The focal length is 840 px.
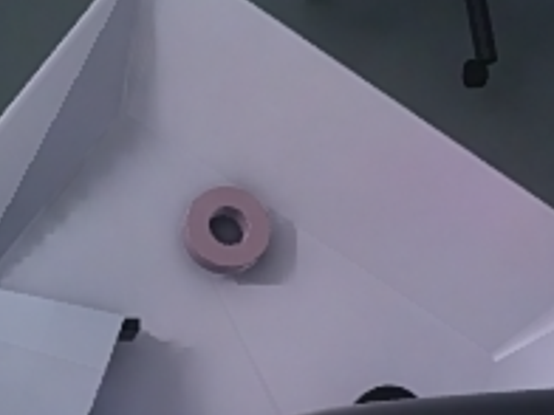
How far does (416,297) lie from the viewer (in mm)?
620

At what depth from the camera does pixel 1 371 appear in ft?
1.565

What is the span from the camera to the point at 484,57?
1562 millimetres

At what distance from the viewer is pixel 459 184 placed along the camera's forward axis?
601 mm

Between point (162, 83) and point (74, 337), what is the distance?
19.8cm

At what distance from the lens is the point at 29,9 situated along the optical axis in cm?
143.2

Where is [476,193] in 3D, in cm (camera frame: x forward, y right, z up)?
(60.1, 14.6, 1.0)

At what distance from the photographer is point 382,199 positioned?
23.91 inches

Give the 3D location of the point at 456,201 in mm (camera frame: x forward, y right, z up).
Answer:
(603, 132, 4)

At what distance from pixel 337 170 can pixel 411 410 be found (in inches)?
20.50

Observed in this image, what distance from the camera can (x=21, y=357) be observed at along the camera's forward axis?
1.584 ft

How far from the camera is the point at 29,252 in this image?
1.823ft

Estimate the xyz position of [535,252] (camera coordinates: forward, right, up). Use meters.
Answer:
(0.606, 0.191, -0.033)

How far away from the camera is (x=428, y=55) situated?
1.640m
